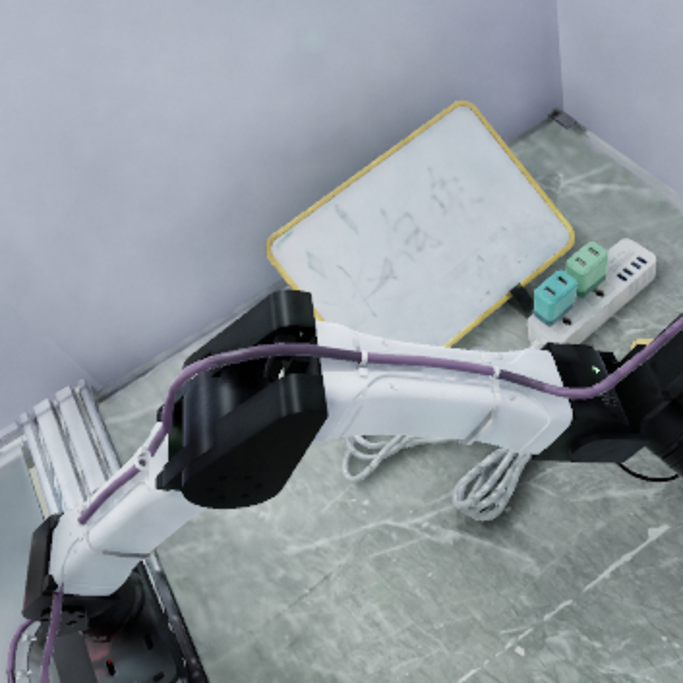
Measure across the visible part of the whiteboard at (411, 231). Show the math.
Physical size ≈ 21.1 cm
Edges: (365, 168), (478, 322)
Size in the image = √((478 - 365)² + (322 - 168)²) = 191 px
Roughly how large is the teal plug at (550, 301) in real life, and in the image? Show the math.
Physical size ≈ 5.7 cm
Edges: (535, 317), (574, 278)
Size in the image = √((574 - 535)² + (317 - 278)²) = 55 px
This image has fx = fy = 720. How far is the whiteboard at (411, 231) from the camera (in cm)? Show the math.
Distance = focal length · physical size / size in the image = 720 · 21.1 / 191 = 79.5 cm
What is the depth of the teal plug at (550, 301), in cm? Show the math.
Distance = focal length · physical size / size in the image = 720 · 5.7 / 55 = 74.6 cm
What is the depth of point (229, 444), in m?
0.415
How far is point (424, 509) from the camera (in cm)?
71.8
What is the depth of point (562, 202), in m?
0.898
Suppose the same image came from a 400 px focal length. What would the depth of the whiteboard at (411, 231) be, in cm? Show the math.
Distance = focal length · physical size / size in the image = 400 · 21.1 / 191 = 44.2 cm
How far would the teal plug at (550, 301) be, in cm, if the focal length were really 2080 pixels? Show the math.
Distance = focal length · physical size / size in the image = 2080 · 5.7 / 55 = 215.6 cm
